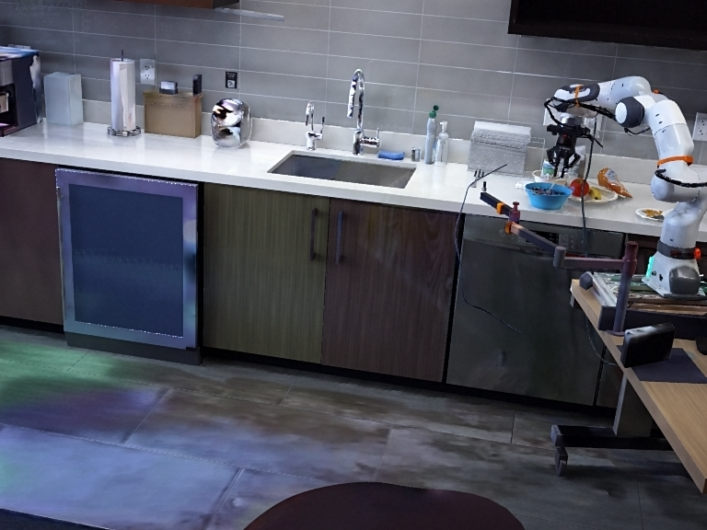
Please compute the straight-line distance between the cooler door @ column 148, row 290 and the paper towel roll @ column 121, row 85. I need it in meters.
Roughly 0.9 m in a straight line.
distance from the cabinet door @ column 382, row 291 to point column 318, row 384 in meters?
~0.5 m
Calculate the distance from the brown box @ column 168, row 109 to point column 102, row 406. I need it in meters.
It's about 1.4 m.
